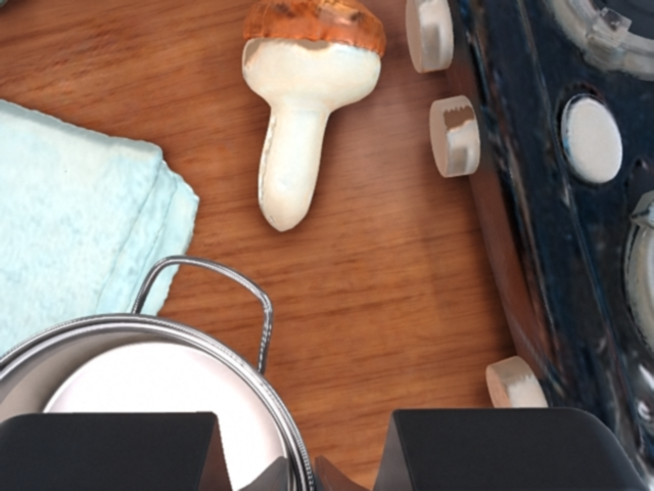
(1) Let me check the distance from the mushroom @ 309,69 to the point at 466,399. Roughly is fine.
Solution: around 14 centimeters
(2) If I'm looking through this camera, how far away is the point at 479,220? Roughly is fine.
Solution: around 23 centimeters
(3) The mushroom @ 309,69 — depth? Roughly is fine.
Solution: around 19 centimeters
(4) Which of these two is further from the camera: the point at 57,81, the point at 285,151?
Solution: the point at 57,81
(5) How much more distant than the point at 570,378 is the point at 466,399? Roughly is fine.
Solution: around 4 centimeters
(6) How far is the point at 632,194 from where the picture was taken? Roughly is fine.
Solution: around 19 centimeters
